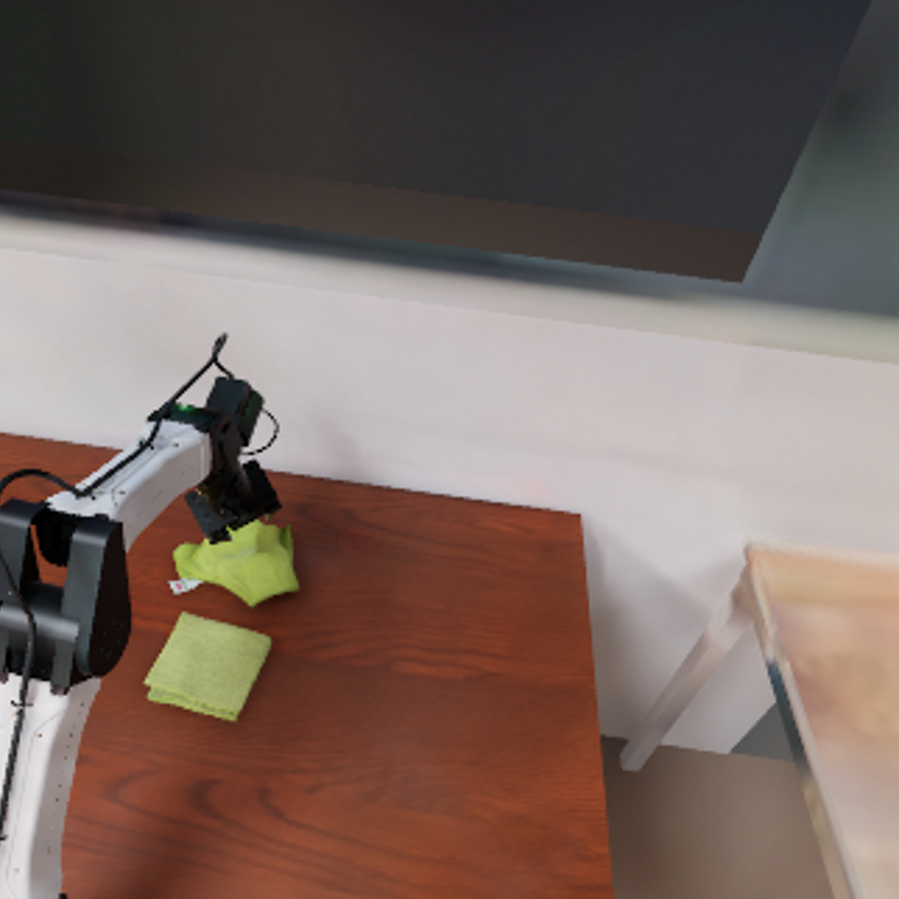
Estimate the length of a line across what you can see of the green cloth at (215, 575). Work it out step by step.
Actual size ≈ 17.9 cm
Edges: (173, 588), (293, 552)
Size in the image = √((293 − 173)² + (588 − 552)²) = 125 px
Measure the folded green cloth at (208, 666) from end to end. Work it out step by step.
Actual size ≈ 13.0 cm
Edges: (159, 653), (256, 680)
Size in the image = √((256 − 159)² + (680 − 653)²) = 101 px
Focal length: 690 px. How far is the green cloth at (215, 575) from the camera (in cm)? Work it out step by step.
Distance = focal length × actual size / size in the image = 690 × 17.9 / 125 = 98.8 cm
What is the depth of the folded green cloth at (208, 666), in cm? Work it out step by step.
Distance = focal length × actual size / size in the image = 690 × 13.0 / 101 = 88.8 cm
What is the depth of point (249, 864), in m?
0.750
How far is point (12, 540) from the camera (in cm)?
51.3
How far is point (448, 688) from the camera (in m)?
0.916
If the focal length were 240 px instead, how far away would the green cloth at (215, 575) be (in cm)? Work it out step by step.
Distance = focal length × actual size / size in the image = 240 × 17.9 / 125 = 34.4 cm
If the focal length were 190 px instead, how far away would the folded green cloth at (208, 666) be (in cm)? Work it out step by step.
Distance = focal length × actual size / size in the image = 190 × 13.0 / 101 = 24.5 cm
